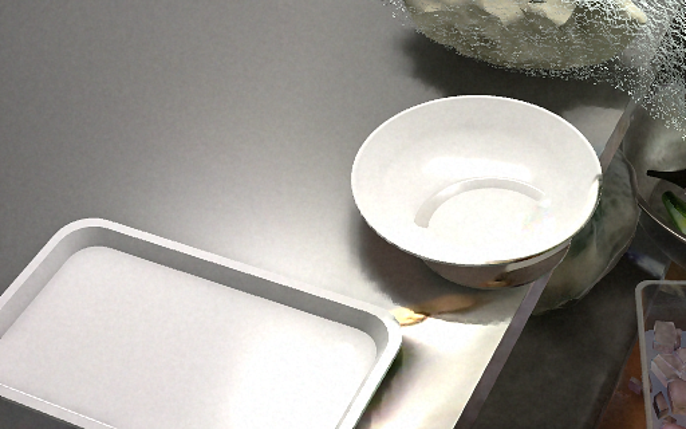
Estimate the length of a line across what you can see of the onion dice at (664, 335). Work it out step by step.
True size ≈ 3.8 cm
Edge pixels: (663, 353), (666, 321)
Size in pixels = sqrt((666 - 663)^2 + (353 - 321)^2) = 32 px
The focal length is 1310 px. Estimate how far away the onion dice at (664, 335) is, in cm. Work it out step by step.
Depth = focal length * true size / size in pixels = 1310 * 3.8 / 32 = 155.6 cm
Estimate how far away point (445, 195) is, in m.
1.054
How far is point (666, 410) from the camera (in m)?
1.400
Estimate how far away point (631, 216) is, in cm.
144.5
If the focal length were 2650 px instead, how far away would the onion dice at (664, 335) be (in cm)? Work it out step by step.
Depth = focal length * true size / size in pixels = 2650 * 3.8 / 32 = 314.7 cm
